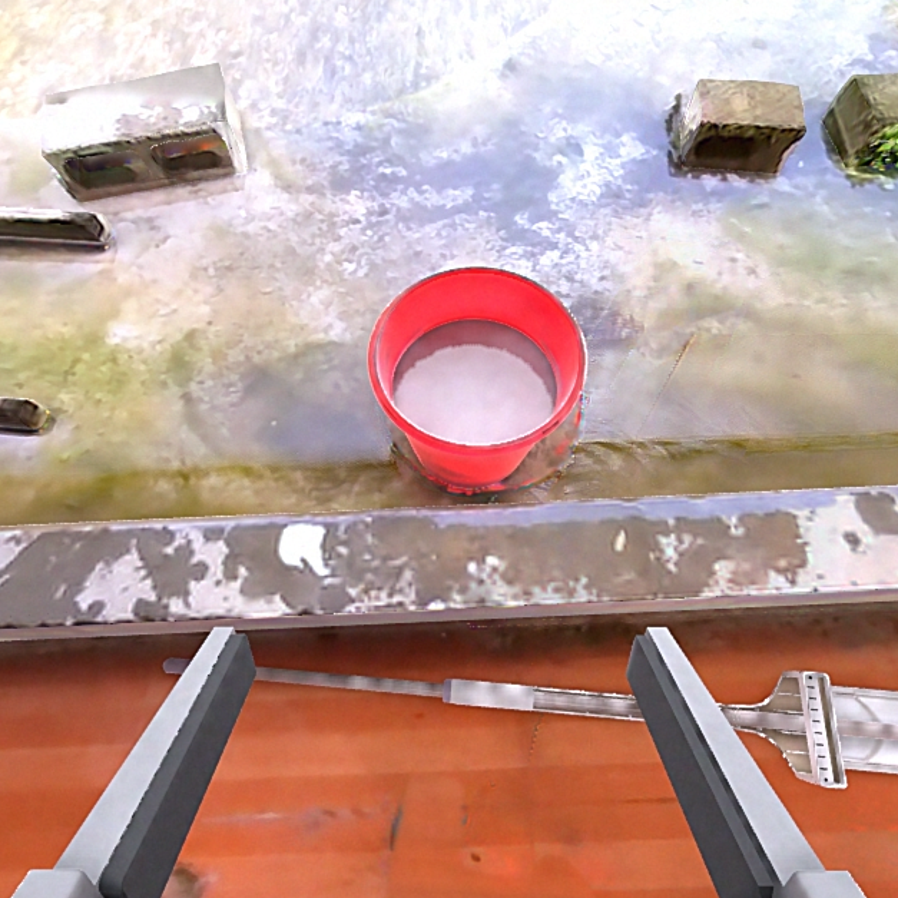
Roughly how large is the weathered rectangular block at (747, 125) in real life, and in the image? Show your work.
Real span ≈ 27.2 cm
Edges: (680, 120), (805, 130)
Span in pixels = √((805 − 680)² + (130 − 120)²) = 125 px
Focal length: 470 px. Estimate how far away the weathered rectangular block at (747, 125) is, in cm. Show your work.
Depth = focal length × real span ÷ span in pixels = 470 × 27.2 ÷ 125 = 102.3 cm
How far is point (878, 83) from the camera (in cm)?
106.8
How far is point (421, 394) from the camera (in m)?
0.745
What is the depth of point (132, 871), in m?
0.063
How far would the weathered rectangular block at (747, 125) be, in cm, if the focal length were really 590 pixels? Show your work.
Depth = focal length × real span ÷ span in pixels = 590 × 27.2 ÷ 125 = 128.4 cm
